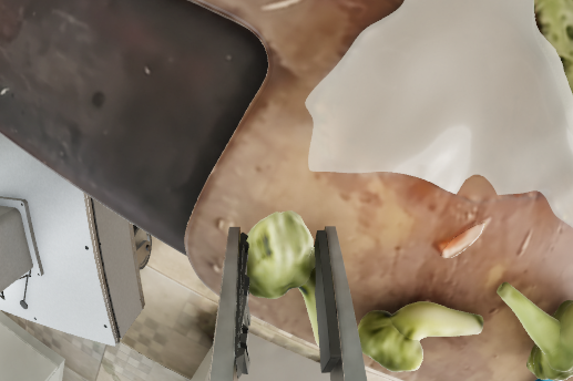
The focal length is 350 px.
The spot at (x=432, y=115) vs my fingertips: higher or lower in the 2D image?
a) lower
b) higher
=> b
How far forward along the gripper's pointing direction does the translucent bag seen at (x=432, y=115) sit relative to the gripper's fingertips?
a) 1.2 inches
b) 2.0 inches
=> a
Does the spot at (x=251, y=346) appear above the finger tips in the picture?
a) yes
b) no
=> b
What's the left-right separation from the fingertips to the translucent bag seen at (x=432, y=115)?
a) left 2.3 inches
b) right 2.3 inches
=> b
